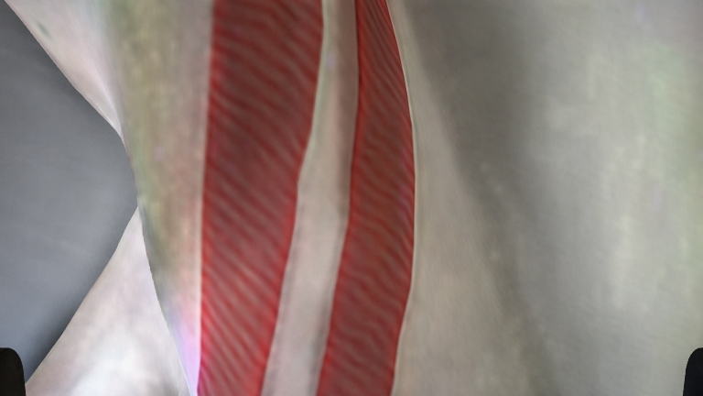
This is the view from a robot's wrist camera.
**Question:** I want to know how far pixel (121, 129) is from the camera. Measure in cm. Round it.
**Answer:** 10 centimeters

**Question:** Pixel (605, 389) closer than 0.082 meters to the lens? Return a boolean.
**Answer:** false

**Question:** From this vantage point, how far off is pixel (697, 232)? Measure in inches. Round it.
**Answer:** 5 inches

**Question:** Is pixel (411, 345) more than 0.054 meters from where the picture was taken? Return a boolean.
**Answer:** true

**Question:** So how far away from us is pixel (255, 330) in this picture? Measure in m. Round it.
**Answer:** 0.09 meters

